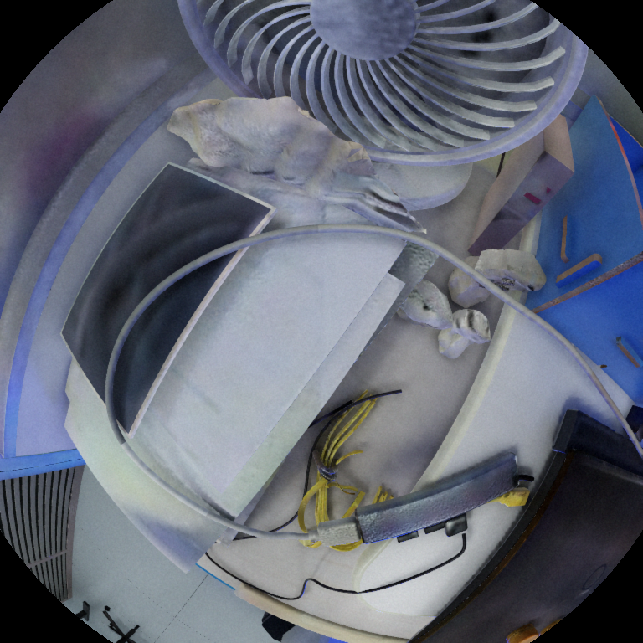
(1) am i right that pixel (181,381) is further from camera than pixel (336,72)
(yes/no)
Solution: Yes.
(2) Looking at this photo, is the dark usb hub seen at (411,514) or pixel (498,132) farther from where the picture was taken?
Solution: The dark usb hub seen at (411,514).
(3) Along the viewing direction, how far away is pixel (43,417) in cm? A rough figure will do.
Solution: Roughly 16 centimeters.
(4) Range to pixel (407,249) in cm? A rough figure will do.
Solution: Roughly 18 centimeters.
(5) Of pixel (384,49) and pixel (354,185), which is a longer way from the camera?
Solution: Pixel (354,185).
